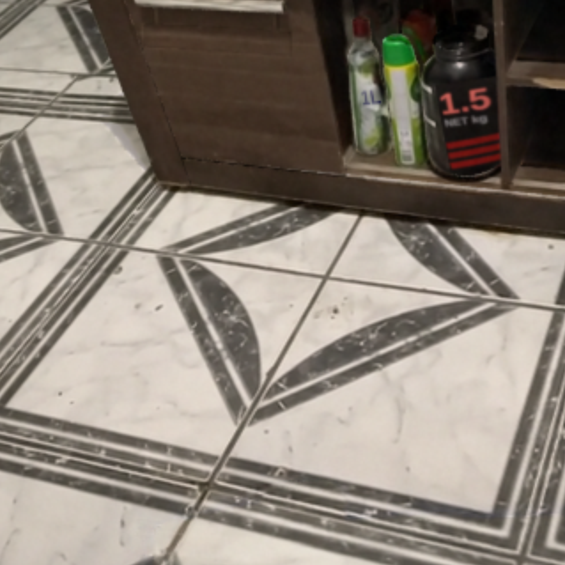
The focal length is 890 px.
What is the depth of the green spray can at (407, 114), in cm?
151.6
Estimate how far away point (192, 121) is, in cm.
162.6
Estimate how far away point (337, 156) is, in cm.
156.3
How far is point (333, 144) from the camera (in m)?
1.546
